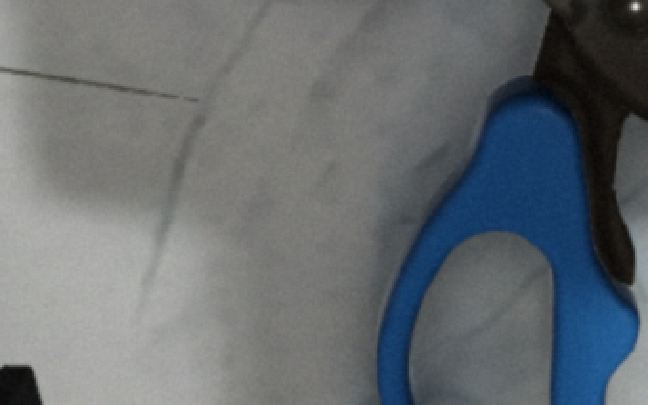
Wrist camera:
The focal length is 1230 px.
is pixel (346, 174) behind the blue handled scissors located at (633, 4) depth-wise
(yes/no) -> yes
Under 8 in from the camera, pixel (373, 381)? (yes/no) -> no
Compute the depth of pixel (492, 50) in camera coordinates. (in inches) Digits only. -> 8.5
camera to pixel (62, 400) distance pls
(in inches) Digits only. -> 9.9
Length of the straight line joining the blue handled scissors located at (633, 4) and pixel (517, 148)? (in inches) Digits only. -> 1.2
